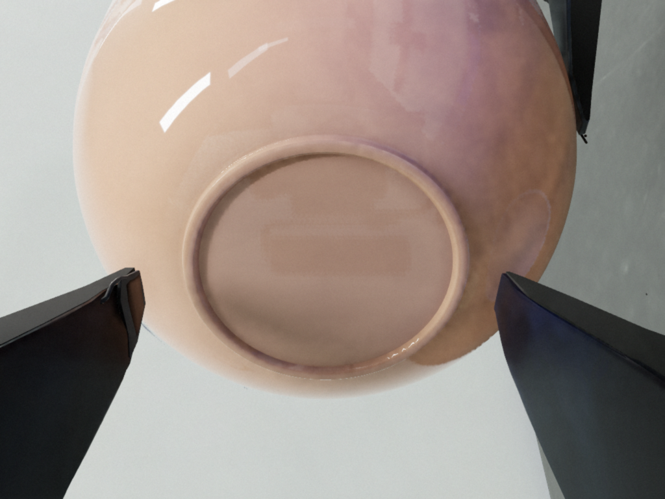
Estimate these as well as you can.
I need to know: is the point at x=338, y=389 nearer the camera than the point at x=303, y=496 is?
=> Yep.
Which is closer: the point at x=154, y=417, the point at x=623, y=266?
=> The point at x=623, y=266.
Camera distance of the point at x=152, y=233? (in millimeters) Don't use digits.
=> One hundred forty-three millimetres.
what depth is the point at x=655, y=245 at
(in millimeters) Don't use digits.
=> Four hundred ninety-one millimetres.
